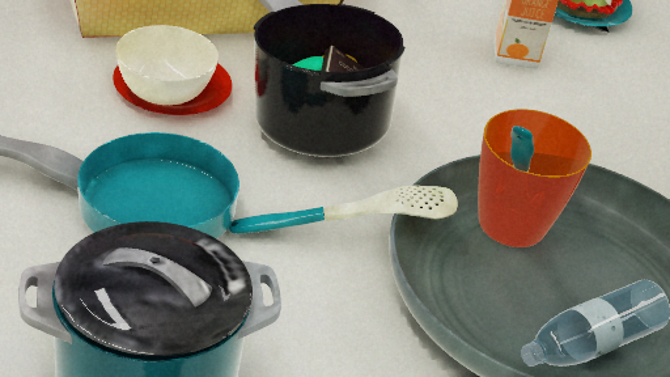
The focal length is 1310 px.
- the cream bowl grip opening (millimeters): 79
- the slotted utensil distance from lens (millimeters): 925
